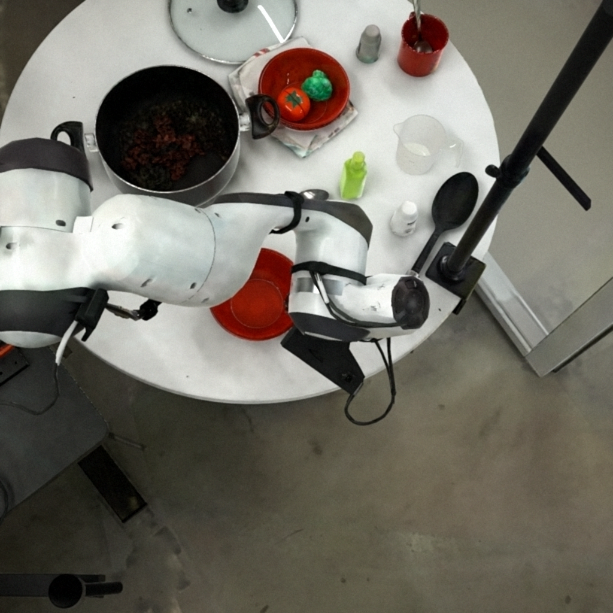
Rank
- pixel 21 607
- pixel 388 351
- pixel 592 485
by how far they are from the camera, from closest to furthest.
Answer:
pixel 388 351, pixel 21 607, pixel 592 485

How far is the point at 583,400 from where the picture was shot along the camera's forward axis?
7.231ft

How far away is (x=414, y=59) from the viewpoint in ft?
5.181

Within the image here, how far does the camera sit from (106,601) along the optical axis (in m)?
1.992

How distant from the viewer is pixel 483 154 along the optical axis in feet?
5.202

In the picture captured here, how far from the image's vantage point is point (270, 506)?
2.079m

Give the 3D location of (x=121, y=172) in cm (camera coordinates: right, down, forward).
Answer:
(-32.8, -23.7, 152.9)

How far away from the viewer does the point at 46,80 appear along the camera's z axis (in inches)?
62.39

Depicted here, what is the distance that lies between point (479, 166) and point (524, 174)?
0.444 metres

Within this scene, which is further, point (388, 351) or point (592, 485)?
point (592, 485)

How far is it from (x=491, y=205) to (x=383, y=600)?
115.5 cm

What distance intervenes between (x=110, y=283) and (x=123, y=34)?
2.966ft

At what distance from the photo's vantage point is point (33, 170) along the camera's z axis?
86.5cm

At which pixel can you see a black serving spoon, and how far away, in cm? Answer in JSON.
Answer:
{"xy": [454, 212], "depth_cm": 154.1}

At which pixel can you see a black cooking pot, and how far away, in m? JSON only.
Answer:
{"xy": [211, 95], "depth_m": 1.535}

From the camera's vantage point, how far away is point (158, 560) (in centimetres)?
202.6

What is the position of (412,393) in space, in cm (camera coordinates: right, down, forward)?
(26.9, 21.9, 218.7)

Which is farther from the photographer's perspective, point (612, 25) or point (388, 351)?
point (388, 351)

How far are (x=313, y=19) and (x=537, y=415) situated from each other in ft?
3.726

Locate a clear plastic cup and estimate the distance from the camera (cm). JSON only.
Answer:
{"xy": [419, 137], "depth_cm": 156.8}
